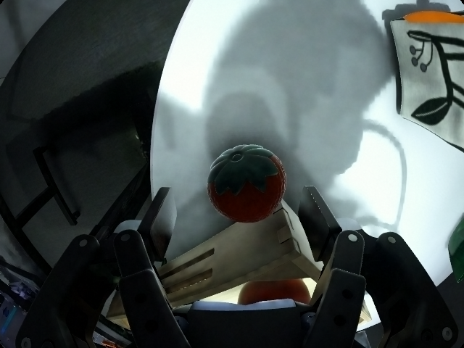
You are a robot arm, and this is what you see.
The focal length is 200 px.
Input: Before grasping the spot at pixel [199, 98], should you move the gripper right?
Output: No.
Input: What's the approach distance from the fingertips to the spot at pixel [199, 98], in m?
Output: 0.021 m.
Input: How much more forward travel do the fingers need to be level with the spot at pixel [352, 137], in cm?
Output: 2.1 cm.
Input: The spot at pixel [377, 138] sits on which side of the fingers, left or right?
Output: Right.
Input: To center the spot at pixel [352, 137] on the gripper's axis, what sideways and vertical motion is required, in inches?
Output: Right by 3.3 in and up by 1.3 in.
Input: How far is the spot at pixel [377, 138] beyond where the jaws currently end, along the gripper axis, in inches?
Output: 0.8 in.
